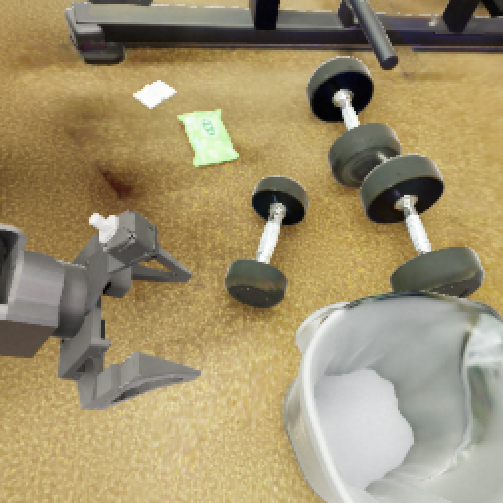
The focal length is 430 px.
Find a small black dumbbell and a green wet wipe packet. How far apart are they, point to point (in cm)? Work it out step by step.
Small black dumbbell: at (269, 191), depth: about 79.7 cm
Green wet wipe packet: at (211, 150), depth: about 89.3 cm
Difference in the image plane: about 16.9 cm
Depth difference = 89.3 - 79.7 = 9.6 cm
Distance = sqrt(difference in the image plane^2 + depth difference^2) = sqrt(16.9^2 + 9.6^2) = 19.4 cm
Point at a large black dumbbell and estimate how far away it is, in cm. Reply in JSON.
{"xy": [400, 197], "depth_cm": 85.4}
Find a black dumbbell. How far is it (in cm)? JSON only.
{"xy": [364, 146], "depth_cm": 83.8}
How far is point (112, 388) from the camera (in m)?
0.305
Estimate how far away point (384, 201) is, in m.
0.853
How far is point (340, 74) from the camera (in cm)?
91.8
